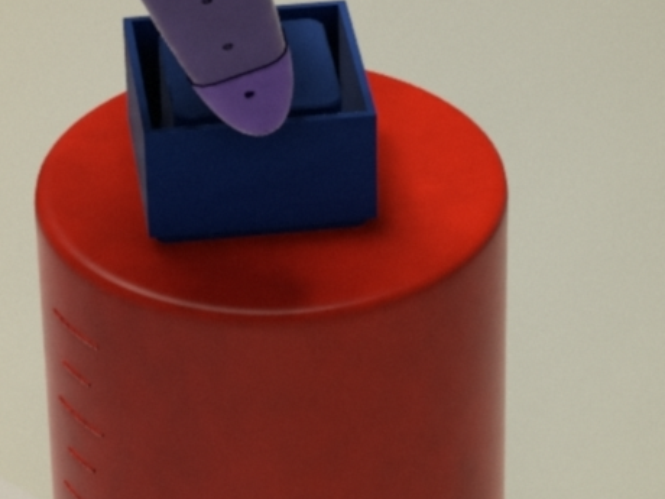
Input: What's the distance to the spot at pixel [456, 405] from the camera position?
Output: Approximately 55.6cm.
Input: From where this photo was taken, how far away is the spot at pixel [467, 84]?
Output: It's roughly 76.0cm from the lens.
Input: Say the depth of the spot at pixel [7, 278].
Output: 71.0cm.
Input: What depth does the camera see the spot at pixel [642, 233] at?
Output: Looks like 71.8cm.
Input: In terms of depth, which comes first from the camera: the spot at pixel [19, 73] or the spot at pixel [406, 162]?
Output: Pretty sure it's the spot at pixel [406, 162].
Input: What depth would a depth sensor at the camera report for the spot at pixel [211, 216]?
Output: 54.4cm or so.
